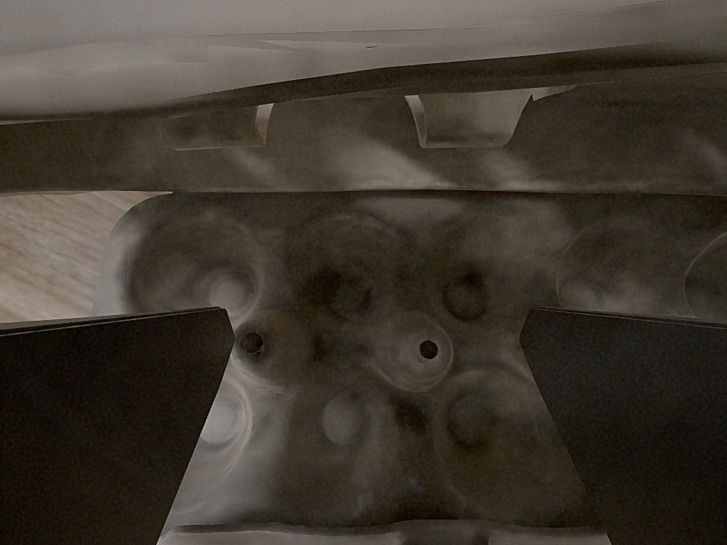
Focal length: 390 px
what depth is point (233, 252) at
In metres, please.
around 0.150 metres

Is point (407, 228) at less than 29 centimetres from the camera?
yes

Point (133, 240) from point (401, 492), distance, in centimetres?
around 11.3 centimetres

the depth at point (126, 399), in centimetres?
around 5.7 centimetres

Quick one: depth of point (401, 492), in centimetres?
around 11.0 centimetres

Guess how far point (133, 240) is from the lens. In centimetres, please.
around 12.6 centimetres

